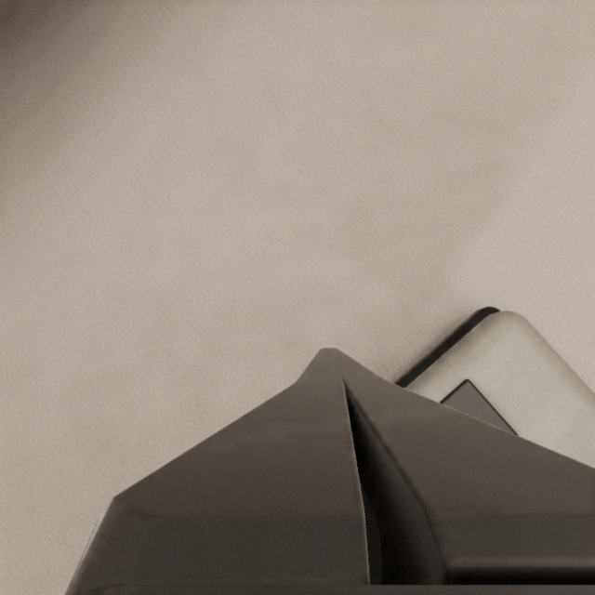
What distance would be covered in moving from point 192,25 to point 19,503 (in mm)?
970

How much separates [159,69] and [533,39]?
75.9cm

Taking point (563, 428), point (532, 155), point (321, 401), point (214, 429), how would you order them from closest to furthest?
1. point (321, 401)
2. point (563, 428)
3. point (214, 429)
4. point (532, 155)

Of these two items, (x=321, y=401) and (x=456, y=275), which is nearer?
(x=321, y=401)

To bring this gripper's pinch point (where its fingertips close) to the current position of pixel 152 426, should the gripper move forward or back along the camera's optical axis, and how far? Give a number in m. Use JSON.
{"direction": "forward", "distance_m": 0.786}

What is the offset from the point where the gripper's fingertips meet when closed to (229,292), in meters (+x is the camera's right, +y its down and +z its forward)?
(-0.135, -0.027, 0.822)

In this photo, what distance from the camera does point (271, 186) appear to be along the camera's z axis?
965mm

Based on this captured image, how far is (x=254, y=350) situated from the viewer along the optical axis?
917 mm

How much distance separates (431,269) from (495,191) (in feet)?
0.656

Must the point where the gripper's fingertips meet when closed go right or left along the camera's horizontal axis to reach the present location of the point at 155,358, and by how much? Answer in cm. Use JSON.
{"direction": "left", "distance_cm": 26.8}

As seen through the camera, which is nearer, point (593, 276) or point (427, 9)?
point (593, 276)

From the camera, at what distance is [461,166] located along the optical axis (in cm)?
96.9

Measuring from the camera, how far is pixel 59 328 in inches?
36.40

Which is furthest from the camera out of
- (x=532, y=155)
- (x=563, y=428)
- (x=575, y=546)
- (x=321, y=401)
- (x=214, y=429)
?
(x=532, y=155)

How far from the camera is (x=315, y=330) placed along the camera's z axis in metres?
0.922

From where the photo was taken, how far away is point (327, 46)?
1.010 m

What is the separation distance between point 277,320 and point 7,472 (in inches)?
21.67

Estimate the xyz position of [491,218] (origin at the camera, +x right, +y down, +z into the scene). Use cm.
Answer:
(37.1, -15.0, 95.3)

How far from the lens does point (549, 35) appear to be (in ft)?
3.317

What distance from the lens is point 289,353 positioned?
36.06 inches

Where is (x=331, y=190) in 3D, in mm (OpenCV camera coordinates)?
(66, -208, 963)

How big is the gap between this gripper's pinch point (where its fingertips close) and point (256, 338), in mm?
815

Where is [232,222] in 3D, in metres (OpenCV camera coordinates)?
(-0.124, -0.143, 0.954)

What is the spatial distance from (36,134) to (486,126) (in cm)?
88.8

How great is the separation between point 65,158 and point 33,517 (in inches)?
26.23

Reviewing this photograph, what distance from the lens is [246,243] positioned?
94.8 cm

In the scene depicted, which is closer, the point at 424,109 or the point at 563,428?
the point at 563,428
